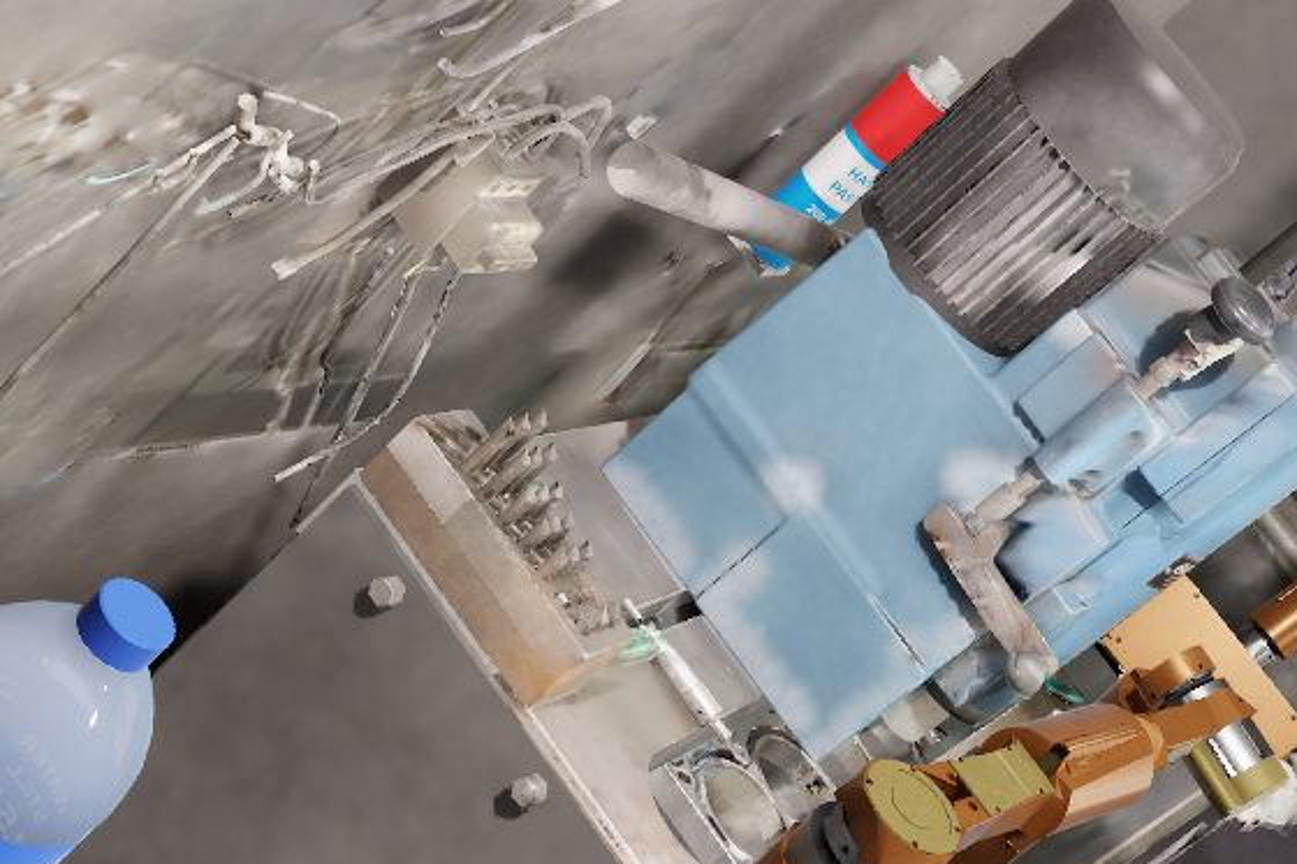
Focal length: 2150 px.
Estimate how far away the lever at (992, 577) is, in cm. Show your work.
Real span ≈ 13.3 cm
Opposite edges: (953, 505), (1047, 678)
Span in the image = √((1047 - 953)² + (678 - 505)²) = 197 px
Distance from the camera = focal length · real span / span in the image = 2150 · 13.3 / 197 = 145.2 cm
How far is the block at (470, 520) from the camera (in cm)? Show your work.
Real span ≈ 18.9 cm
Opposite edges: (404, 428), (586, 680)
Span in the image = √((586 - 404)² + (680 - 428)²) = 311 px
Distance from the camera = focal length · real span / span in the image = 2150 · 18.9 / 311 = 130.7 cm
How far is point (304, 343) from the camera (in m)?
1.459
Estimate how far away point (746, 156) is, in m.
1.674
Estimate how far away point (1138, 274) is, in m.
1.426
